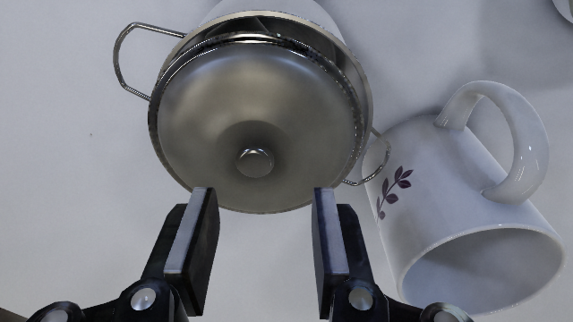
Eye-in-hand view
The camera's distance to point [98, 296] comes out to 13.8 inches.
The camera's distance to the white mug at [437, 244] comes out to 5.8 inches.
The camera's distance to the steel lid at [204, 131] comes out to 5.2 inches.
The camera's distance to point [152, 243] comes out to 11.7 inches.
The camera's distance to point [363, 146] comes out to 5.9 inches.
